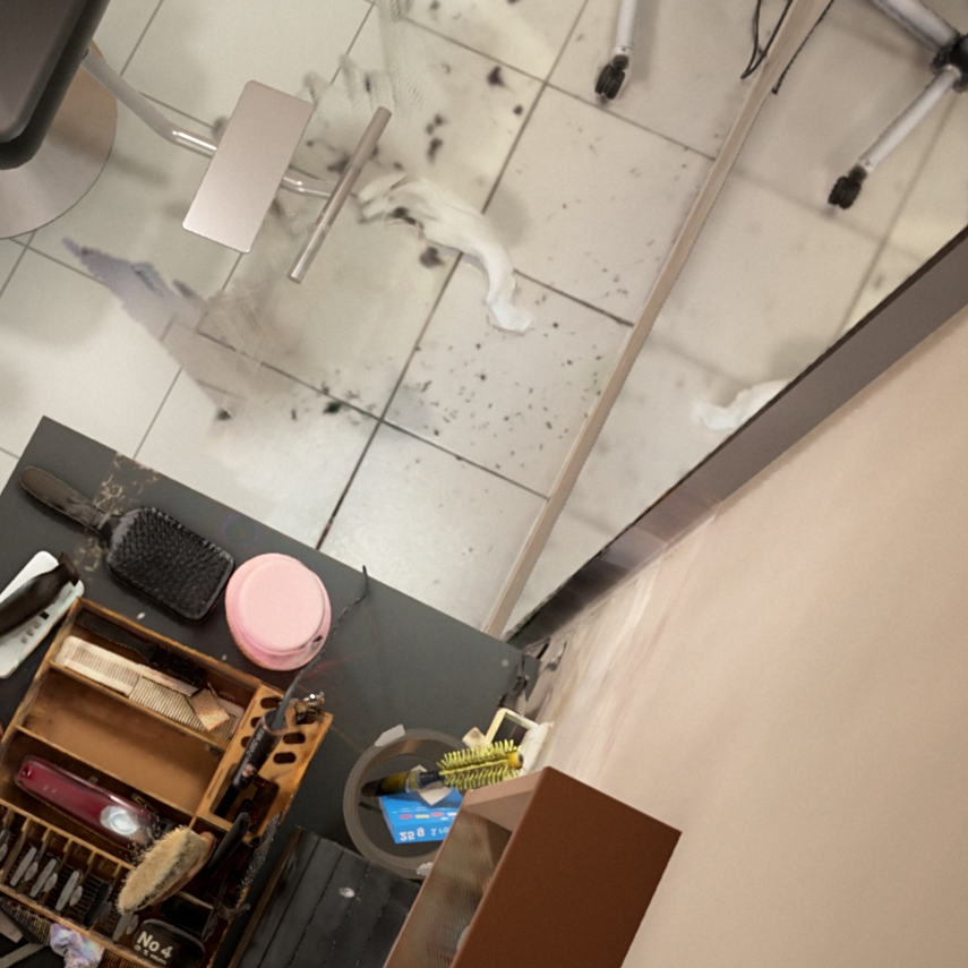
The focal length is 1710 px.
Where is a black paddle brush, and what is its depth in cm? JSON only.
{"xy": [173, 556], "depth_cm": 191.2}
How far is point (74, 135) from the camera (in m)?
3.053
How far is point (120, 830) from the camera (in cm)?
183.2
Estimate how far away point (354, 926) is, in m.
1.679
